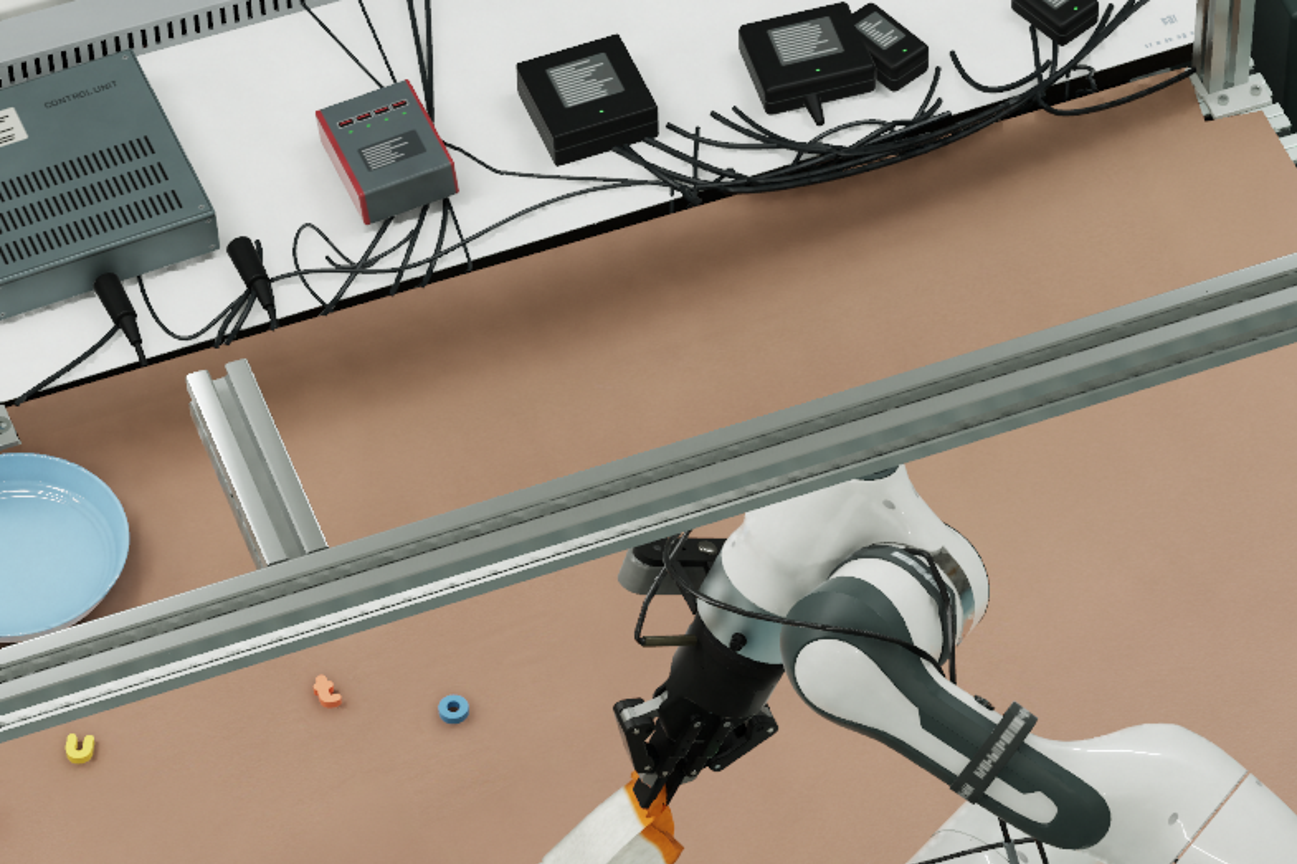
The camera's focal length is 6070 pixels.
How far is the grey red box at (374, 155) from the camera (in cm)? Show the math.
Actual size ≈ 10.1 cm
Edge pixels: (335, 170), (439, 133)
Size in the image = √((439 − 335)² + (170 − 133)²) = 110 px
Distance from the camera = focal length × actual size ÷ size in the image = 6070 × 10.1 ÷ 110 = 557.3 cm
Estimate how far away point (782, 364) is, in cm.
528.0
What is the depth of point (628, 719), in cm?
432.7
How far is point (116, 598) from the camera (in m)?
5.123
